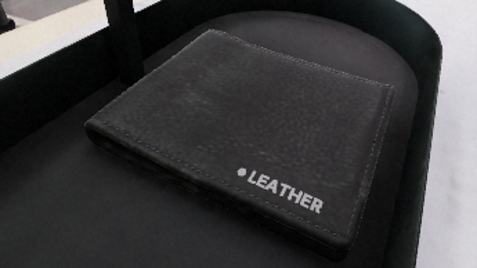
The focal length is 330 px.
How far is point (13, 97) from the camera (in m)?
0.132
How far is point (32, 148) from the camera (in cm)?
13.9
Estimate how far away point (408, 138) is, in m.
0.159
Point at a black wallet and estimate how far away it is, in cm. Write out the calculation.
Location: (191, 116)
Endpoints: (151, 71), (371, 179)
Apparent size = √((371 − 151)² + (179 − 71)²) = 245 px
Physical size ≈ 10.8 cm
Distance = focal length × physical size ÷ apparent size = 330 × 10.8 ÷ 245 = 14.5 cm
